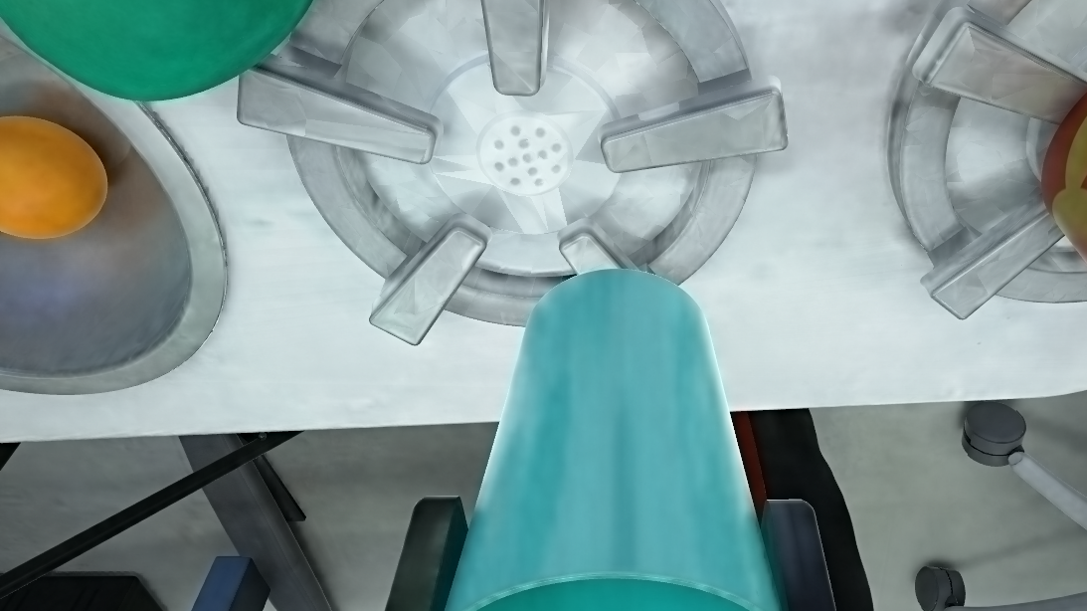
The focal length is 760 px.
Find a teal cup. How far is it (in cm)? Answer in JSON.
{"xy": [669, 579], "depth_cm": 8.9}
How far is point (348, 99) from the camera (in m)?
0.188
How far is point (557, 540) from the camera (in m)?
0.093
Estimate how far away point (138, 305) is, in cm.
29.2
